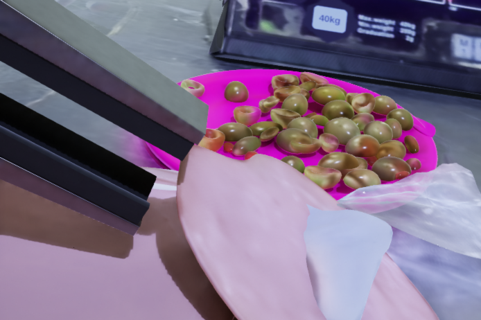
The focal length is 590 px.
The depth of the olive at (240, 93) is 0.40 metres.
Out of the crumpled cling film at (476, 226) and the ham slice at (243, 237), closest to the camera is the ham slice.
